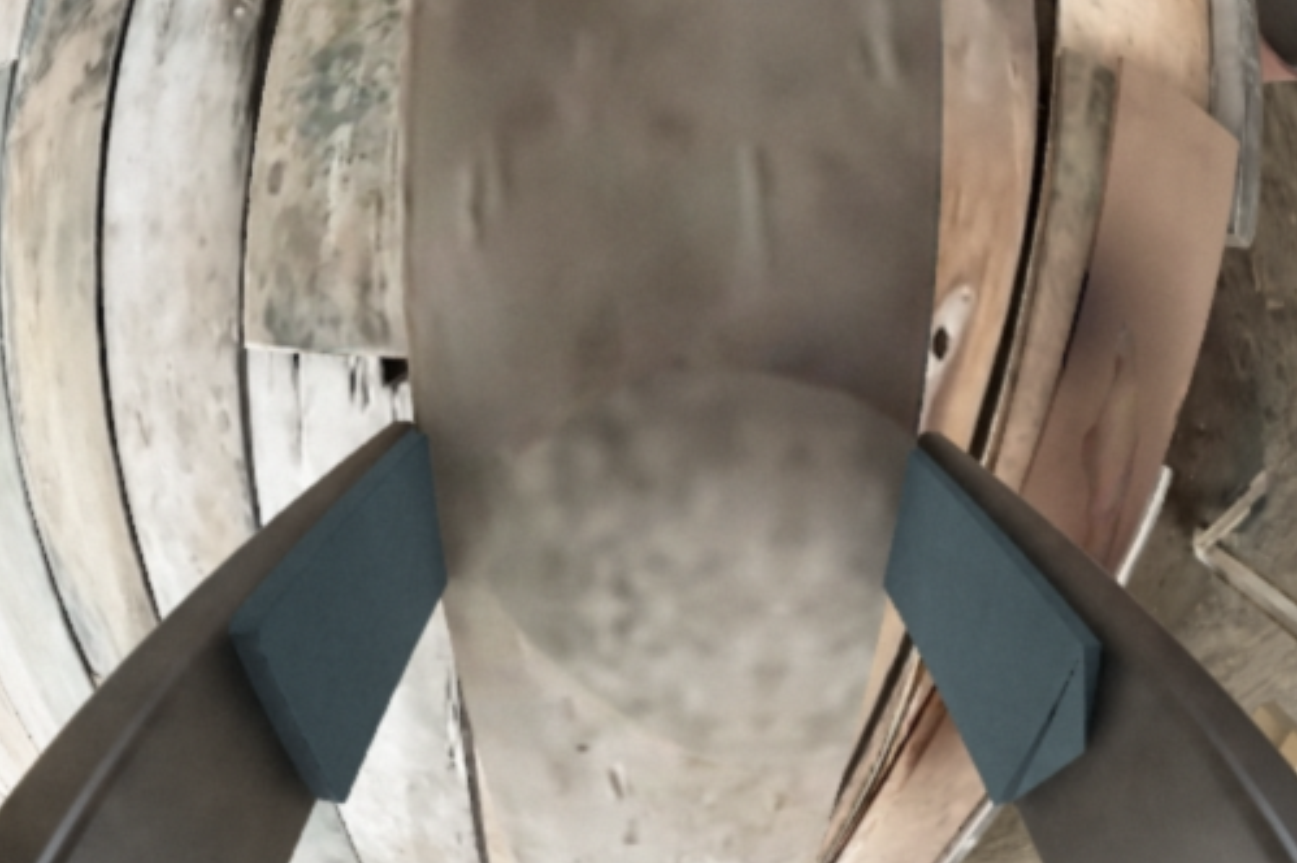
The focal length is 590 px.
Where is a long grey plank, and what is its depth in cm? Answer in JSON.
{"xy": [653, 66], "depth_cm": 5.3}
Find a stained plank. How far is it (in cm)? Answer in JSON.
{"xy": [66, 458], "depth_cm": 15.7}
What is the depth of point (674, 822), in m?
0.100
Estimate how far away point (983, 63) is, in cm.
12.6
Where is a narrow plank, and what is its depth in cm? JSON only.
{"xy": [1092, 133], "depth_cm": 13.1}
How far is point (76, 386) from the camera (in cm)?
14.8
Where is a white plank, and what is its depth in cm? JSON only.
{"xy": [209, 445], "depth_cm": 16.7}
